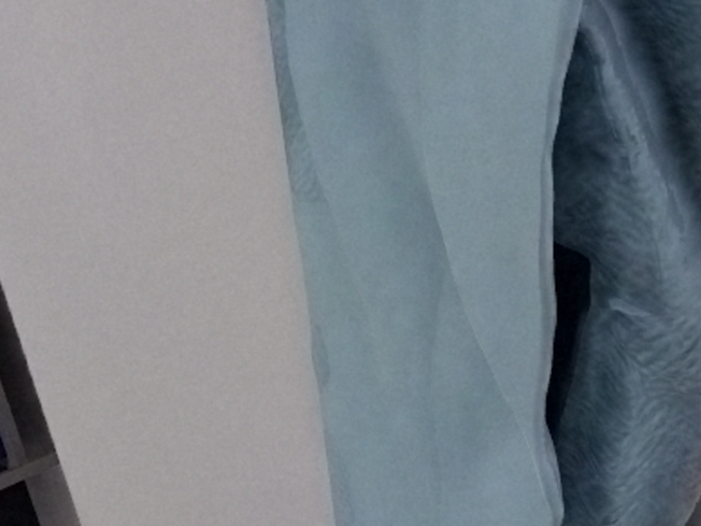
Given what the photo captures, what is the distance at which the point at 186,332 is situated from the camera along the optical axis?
0.340 meters

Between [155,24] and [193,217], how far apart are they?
47 millimetres

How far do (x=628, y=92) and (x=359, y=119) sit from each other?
0.229 ft

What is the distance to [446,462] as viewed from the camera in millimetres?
227

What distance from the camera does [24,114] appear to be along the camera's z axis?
1.260 ft

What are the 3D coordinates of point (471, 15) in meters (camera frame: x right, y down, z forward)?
(0.016, -0.032, 0.167)

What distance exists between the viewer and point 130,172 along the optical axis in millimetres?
335

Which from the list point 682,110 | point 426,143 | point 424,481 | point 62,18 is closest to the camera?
point 682,110

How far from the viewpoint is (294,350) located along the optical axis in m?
0.294

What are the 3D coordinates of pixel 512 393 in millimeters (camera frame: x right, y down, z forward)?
(22, 18, 176)

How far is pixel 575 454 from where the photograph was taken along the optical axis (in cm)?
19.6

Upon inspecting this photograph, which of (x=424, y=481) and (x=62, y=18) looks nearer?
(x=424, y=481)

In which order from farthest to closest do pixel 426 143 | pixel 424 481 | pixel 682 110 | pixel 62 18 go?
pixel 62 18 → pixel 424 481 → pixel 426 143 → pixel 682 110

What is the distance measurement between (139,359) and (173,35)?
115 mm

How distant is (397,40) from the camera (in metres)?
0.204

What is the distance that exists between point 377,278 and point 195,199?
3.58 inches

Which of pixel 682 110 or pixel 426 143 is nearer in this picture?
pixel 682 110

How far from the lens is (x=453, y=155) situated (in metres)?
0.184

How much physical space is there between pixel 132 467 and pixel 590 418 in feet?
0.808

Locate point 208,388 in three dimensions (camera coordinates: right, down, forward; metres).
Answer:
(-0.037, 0.033, 0.340)

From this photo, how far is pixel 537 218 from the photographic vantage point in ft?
0.488

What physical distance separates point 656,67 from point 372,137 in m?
0.066

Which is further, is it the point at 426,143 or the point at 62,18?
the point at 62,18
